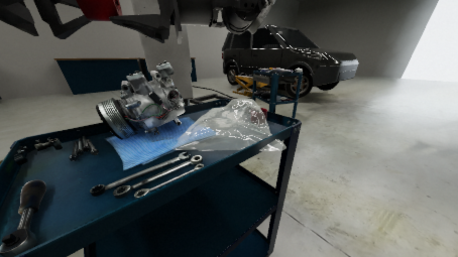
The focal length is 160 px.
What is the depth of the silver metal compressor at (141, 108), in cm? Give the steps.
Real size ≈ 14.6 cm
Edges: (129, 74), (149, 132)
Size in the image = sqrt((149 - 129)^2 + (132 - 74)^2) = 61 px
Distance = focal length * real size / size in the image = 160 * 14.6 / 61 = 38.3 cm
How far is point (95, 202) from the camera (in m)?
0.250
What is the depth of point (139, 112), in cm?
38.5
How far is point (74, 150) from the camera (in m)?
0.367
